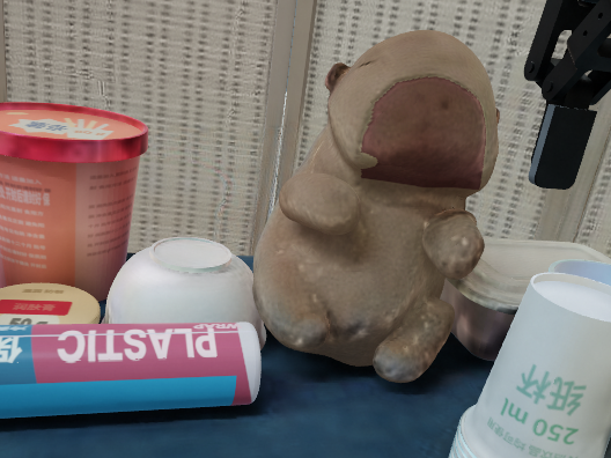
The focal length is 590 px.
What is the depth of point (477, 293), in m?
0.397
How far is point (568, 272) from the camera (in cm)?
35.3
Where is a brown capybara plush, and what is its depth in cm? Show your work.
Location: (365, 216)
Opposite edges: (326, 356), (455, 38)
Size in the image = √((455 − 326)² + (356 − 38)²) = 343 px
Actual size ≈ 19.8 cm
Distance = focal length × actual size / size in the image = 590 × 19.8 / 343 = 34.1 cm
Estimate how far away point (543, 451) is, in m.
0.264
